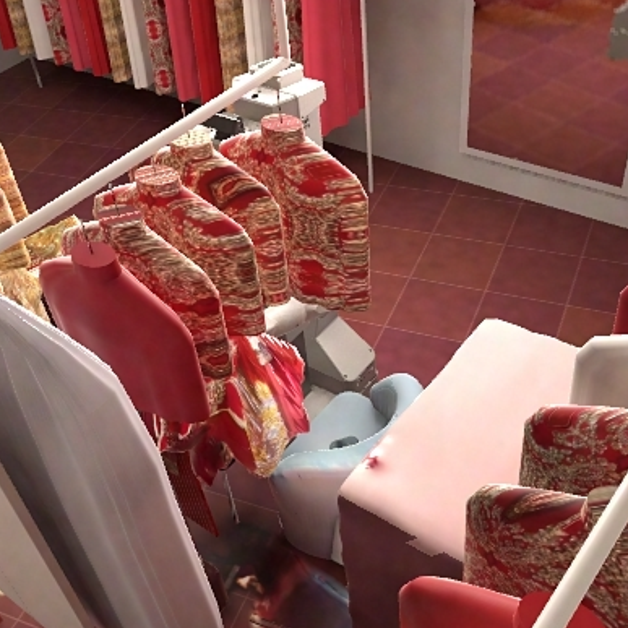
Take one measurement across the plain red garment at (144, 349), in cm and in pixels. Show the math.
Physical span ≈ 45.1 cm
Endpoints: (56, 258), (209, 416)
Span in pixels = √((209 − 56)² + (416 − 258)²) = 220 px
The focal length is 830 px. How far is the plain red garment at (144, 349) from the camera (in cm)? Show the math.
Depth = focal length × physical span / span in pixels = 830 × 45.1 / 220 = 170.2 cm
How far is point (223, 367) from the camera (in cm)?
181.1
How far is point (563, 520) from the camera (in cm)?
111.6
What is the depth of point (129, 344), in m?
1.629
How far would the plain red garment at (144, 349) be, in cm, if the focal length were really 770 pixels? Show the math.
Depth = focal length × physical span / span in pixels = 770 × 45.1 / 220 = 157.8 cm
